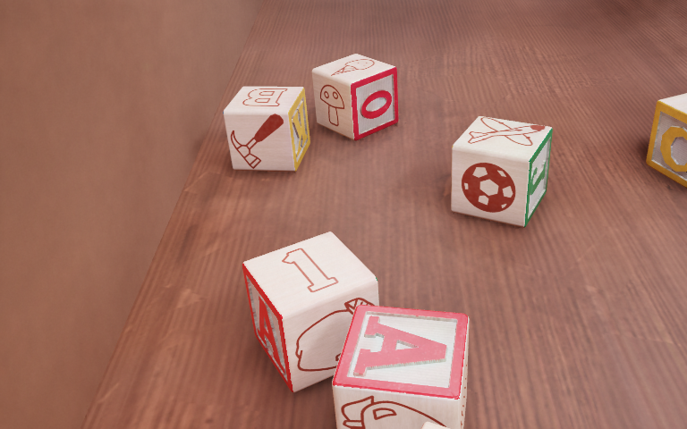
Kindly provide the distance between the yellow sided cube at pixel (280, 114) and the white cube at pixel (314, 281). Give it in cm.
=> Approximately 12.1 cm
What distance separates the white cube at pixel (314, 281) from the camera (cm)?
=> Approximately 19.3 cm
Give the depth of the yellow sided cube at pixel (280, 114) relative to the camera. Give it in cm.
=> Approximately 29.6 cm
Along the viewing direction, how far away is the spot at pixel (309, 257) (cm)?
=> Approximately 20.3 cm
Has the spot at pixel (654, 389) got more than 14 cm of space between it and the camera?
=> Yes
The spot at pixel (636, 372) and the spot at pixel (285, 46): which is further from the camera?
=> The spot at pixel (285, 46)
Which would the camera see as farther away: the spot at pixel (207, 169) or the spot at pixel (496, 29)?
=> The spot at pixel (496, 29)
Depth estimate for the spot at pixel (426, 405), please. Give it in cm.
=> Approximately 15.6 cm
